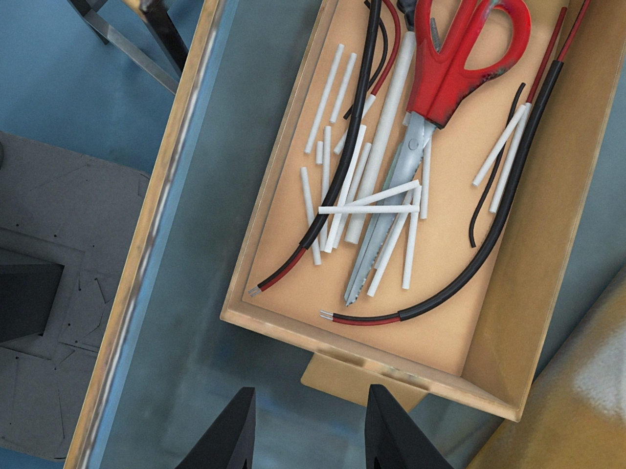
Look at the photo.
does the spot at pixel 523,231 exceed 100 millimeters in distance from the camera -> yes
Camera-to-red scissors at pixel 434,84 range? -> 241 millimeters
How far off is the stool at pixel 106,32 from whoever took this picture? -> 936 millimeters
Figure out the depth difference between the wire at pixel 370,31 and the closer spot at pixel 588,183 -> 52 millimeters
